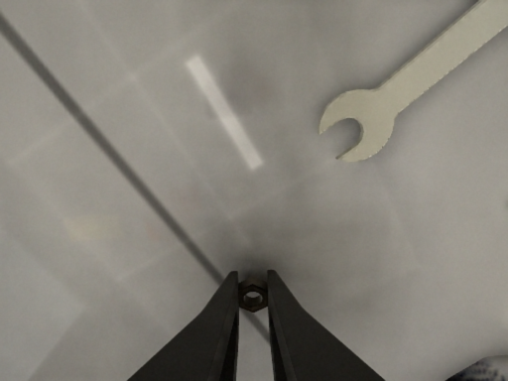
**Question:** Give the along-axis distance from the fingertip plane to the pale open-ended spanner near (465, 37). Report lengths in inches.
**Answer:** 0.2 in

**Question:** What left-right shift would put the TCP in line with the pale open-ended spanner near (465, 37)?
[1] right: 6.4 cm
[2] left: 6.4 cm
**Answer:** [1] right: 6.4 cm

